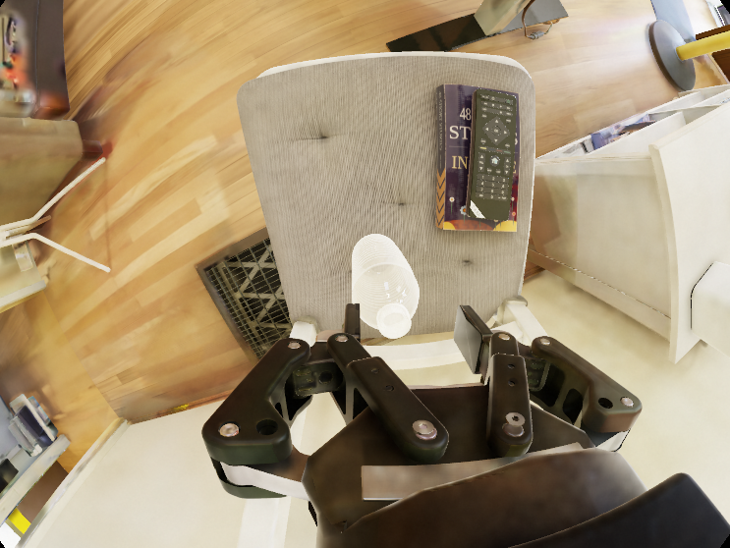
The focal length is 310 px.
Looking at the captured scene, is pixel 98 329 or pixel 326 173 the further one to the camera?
pixel 98 329

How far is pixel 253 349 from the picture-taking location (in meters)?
1.03

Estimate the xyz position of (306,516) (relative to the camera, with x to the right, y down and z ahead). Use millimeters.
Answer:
(-110, 457, 454)

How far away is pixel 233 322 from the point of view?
3.224ft

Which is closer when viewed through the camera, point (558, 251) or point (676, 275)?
point (676, 275)

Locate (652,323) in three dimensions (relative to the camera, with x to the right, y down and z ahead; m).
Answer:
(0.516, 0.089, 0.382)

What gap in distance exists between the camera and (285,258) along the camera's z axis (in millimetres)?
427

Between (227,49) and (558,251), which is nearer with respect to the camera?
(558,251)

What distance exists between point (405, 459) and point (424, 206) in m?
0.37

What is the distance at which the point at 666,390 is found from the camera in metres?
0.32

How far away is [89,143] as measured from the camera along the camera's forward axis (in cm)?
74.3

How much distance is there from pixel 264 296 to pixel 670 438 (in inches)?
42.30

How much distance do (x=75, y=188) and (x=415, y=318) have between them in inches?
54.64

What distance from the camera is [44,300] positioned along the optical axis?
98.5 centimetres

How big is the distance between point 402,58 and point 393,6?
64.2 cm

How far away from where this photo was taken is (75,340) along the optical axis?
103.9 centimetres

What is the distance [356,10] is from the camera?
0.71 meters
